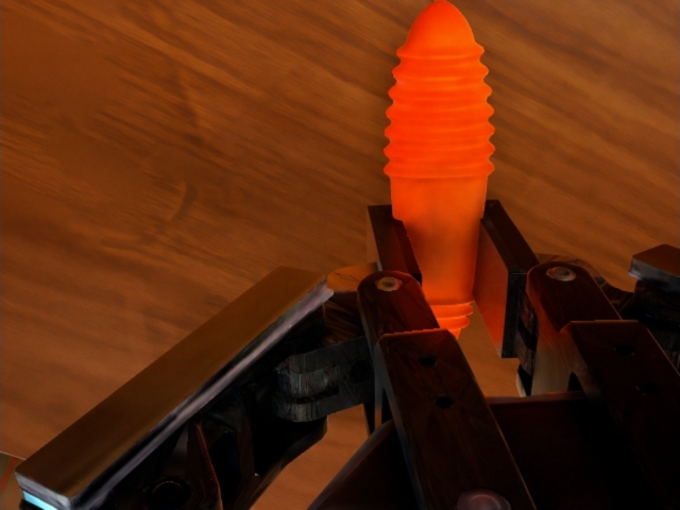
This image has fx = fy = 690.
Question: Give the 3D distance separating the spoon at pixel column 456, row 116 and pixel column 16, row 216. Give it in cm. Just the number.
Answer: 13.0

Question: For this photo, is the spoon at pixel column 456, row 116 or pixel column 38, row 50 closer to the camera?
Answer: spoon at pixel column 456, row 116

Question: Which is further off, pixel column 304, row 6 or pixel column 606, row 179?
Answer: pixel column 606, row 179

Question: I need to know which of pixel column 607, row 154 and pixel column 466, row 483 is farther from the camera.
Answer: pixel column 607, row 154

Question: How far apart are pixel column 606, row 179 and pixel column 607, row 154 in real space, point to point? Give it in cm. Just the number.
Answer: 0.8

Question: Any idea how far pixel column 38, row 50 is from pixel column 304, row 6? Give it in cm. Just the number.
Answer: 6.9

Question: Pixel column 466, row 483 to pixel column 566, row 62, how far? Give it in cm. Just the number.
Answer: 14.5

Question: What's the camera's distance to pixel column 16, row 216? Give it in cm. Just the number.
Answer: 19.9

